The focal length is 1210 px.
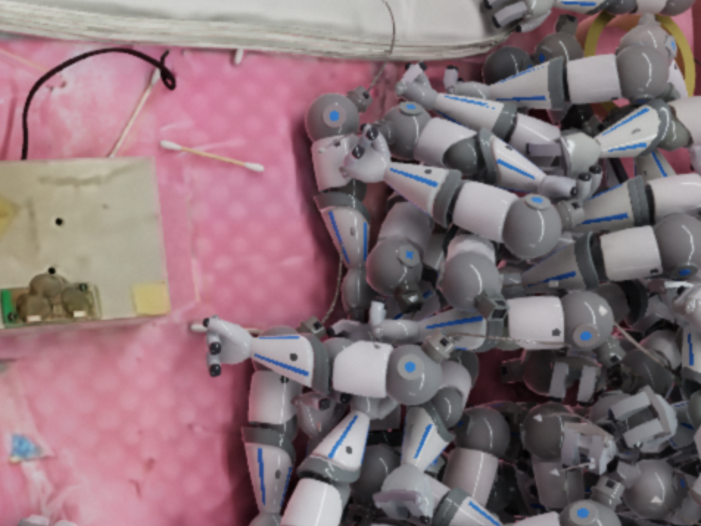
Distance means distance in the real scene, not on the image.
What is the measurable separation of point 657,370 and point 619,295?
0.173 ft

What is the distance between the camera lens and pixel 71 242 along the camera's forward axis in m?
0.658

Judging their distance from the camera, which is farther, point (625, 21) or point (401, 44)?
point (625, 21)

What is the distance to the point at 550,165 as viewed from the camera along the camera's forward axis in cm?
78.7

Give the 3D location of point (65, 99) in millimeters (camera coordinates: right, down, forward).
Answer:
(-172, -99, 722)

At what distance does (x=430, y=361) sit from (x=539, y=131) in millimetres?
182

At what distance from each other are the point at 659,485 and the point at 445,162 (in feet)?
0.765

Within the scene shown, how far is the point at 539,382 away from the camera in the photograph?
79.3 centimetres

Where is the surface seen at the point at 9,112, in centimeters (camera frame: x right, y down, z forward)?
(-20.2, -8.9, 70.8)

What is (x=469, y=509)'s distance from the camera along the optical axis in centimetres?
69.0

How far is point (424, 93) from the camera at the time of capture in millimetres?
781

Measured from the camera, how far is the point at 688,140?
0.766 m

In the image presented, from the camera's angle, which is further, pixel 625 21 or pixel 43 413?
pixel 625 21

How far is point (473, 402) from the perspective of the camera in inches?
31.71

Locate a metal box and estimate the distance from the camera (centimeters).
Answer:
[90,224], 66.3 centimeters

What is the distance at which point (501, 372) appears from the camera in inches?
31.69

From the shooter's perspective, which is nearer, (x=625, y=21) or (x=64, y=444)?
(x=64, y=444)

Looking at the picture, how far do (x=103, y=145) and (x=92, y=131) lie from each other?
0.035ft
